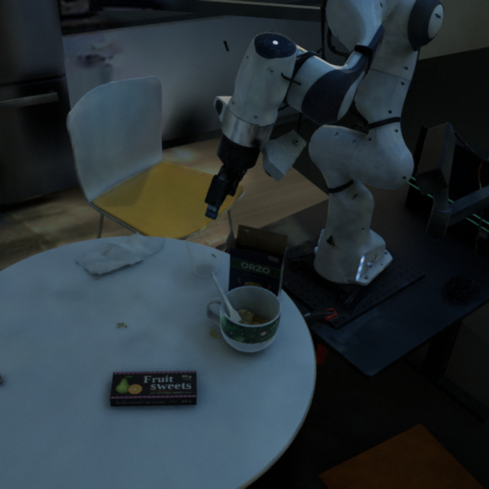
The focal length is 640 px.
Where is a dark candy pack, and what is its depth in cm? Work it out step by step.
Pixel: (155, 394)
Endpoints: (111, 389), (196, 388)
Size in the image = sqrt((196 - 111)^2 + (389 - 388)^2) = 85 px
Physical size ≈ 15.2 cm
Depth = focal length * physical size / size in the image = 640 * 15.2 / 85 = 114.4 cm
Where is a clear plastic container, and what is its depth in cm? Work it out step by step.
Pixel: (210, 245)
Endpoints: (201, 231), (215, 272)
Size in the image = sqrt((215 - 201)^2 + (272 - 231)^2) = 43 px
Physical size ≈ 10.1 cm
Depth = focal length * physical size / size in the image = 640 * 10.1 / 43 = 150.3 cm
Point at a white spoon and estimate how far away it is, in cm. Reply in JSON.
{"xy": [232, 315], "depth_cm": 129.6}
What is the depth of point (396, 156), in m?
1.446
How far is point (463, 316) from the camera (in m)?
1.663
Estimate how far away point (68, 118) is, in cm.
202.7
